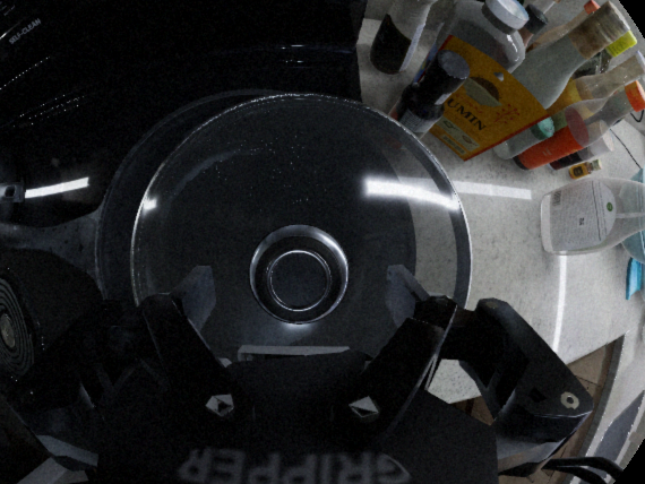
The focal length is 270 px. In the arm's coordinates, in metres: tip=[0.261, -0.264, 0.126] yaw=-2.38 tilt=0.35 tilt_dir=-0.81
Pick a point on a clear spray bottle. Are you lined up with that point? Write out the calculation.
Clear spray bottle: pixel (610, 219)
Going straight down, the gripper lands at: (300, 268)
Error right in the picture: about 0.400 m
Error up in the picture: about 0.046 m
Picture right, in the arm's axes = (cos(yaw), sin(yaw)) = (cos(-2.38), sin(-2.38)) = (-0.724, -0.690)
Picture up, in the arm's axes = (-sin(yaw), cos(yaw)) = (0.690, -0.724)
Move = error right * picture right + error up * picture up = 0.400 * (-0.724, -0.690) + 0.046 * (0.690, -0.724) = (-0.258, -0.309) m
Goal = tip + move = (0.261, -0.264) + (-0.258, -0.309) = (0.003, -0.573) m
Distance to move = sqrt((-0.258)^2 + (-0.309)^2) = 0.403 m
Lined up (within 0.02 m)? 0.403 >= 0.02, so no
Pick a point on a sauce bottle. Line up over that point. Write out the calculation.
Sauce bottle: pixel (584, 124)
Going straight down, the gripper lands at: (300, 268)
Error right in the picture: about 0.332 m
Error up in the picture: about 0.154 m
Picture right, in the arm's axes = (cos(yaw), sin(yaw)) = (cos(-2.38), sin(-2.38)) = (-0.724, -0.690)
Picture up, in the arm's axes = (-sin(yaw), cos(yaw)) = (0.690, -0.724)
Move = error right * picture right + error up * picture up = 0.332 * (-0.724, -0.690) + 0.154 * (0.690, -0.724) = (-0.134, -0.341) m
Goal = tip + move = (0.261, -0.264) + (-0.134, -0.341) = (0.127, -0.605) m
Distance to move = sqrt((-0.134)^2 + (-0.341)^2) = 0.366 m
Already lined up (within 0.02 m)? 0.366 >= 0.02, so no
